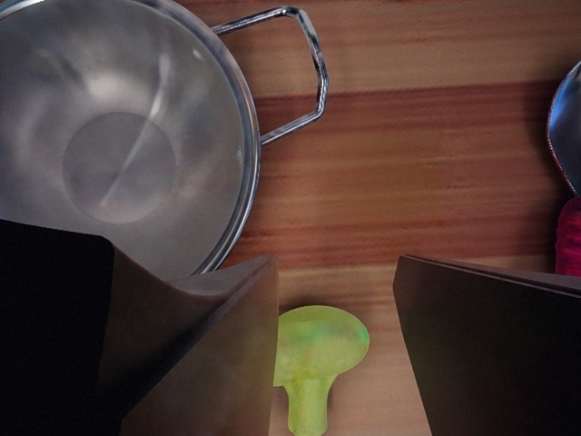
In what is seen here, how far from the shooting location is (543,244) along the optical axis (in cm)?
14.9

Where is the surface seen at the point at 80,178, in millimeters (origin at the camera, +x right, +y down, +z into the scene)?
(-70, -13, 150)

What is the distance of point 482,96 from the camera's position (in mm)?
152

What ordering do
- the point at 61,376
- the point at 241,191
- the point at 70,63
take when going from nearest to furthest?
the point at 61,376, the point at 241,191, the point at 70,63

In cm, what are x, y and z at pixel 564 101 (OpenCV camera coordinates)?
(9.0, -3.8, 14.6)

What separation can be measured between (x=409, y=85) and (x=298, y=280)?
76 millimetres

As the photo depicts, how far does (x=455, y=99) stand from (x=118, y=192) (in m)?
0.12

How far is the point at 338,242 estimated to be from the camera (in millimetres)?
149

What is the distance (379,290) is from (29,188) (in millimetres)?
120

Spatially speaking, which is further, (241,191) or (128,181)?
(128,181)

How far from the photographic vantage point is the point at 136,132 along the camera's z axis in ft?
0.49

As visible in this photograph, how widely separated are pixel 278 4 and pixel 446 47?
2.33 inches

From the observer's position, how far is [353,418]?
0.481ft

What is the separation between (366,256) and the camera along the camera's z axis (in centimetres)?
14.9

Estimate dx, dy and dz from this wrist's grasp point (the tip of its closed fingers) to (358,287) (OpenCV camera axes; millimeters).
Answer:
(11, 11, 43)

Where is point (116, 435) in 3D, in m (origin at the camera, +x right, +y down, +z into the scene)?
(-0.011, 0.014, 0.028)

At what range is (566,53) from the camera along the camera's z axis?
153 millimetres

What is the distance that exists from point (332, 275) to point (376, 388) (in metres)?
0.04

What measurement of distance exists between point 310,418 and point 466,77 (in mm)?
122

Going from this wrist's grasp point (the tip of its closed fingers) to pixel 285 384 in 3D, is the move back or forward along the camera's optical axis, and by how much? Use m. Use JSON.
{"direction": "forward", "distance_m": 0.026}

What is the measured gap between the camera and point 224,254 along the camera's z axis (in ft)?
0.39

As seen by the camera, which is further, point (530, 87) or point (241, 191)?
point (530, 87)

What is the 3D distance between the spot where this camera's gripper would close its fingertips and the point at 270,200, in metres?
0.05

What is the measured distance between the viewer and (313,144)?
151 mm

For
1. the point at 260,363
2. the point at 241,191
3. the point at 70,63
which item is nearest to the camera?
the point at 260,363

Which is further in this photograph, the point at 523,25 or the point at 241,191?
the point at 523,25

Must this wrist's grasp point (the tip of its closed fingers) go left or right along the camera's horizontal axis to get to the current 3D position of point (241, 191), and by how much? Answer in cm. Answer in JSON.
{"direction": "left", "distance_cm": 2.4}
